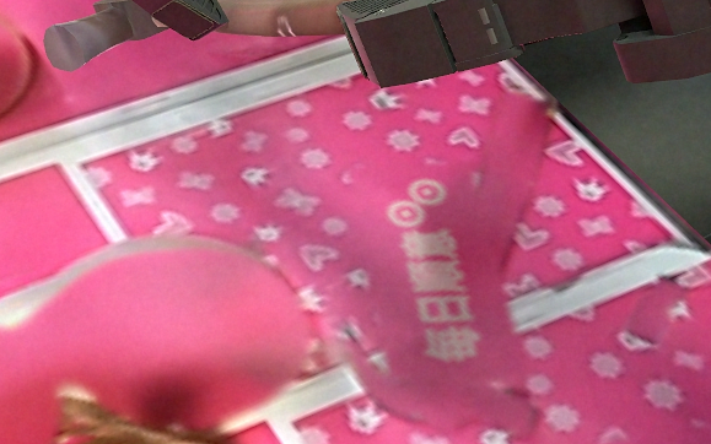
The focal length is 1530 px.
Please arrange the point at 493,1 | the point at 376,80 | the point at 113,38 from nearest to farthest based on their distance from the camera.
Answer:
the point at 493,1
the point at 376,80
the point at 113,38

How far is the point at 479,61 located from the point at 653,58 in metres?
0.065

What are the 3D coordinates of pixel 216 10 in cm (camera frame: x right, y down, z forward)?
(-5.9, -9.0, 64.9)

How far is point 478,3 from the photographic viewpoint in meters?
0.486

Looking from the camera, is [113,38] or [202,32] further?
[113,38]

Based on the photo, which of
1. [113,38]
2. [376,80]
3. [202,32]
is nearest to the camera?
[376,80]

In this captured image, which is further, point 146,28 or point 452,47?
point 146,28

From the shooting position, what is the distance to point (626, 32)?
1.530ft

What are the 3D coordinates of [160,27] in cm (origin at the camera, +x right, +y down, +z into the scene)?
(-9.1, -9.1, 71.2)

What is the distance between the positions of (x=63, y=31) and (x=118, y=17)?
0.029m

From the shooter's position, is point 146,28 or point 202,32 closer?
point 202,32

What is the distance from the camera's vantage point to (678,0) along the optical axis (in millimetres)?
436

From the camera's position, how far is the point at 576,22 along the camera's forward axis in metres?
0.467

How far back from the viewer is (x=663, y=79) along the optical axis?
0.451 m

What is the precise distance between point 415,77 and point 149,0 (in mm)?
181

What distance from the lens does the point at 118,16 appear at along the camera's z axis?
70.8cm

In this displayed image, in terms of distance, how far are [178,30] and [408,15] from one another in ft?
0.613

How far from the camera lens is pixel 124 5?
0.706 metres

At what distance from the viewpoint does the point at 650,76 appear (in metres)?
0.455

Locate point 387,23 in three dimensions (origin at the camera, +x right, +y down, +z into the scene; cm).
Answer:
(1.1, -6.6, 50.9)

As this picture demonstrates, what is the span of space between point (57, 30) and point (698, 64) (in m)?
0.347

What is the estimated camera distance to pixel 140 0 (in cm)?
65.4

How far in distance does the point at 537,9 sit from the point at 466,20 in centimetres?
2.5
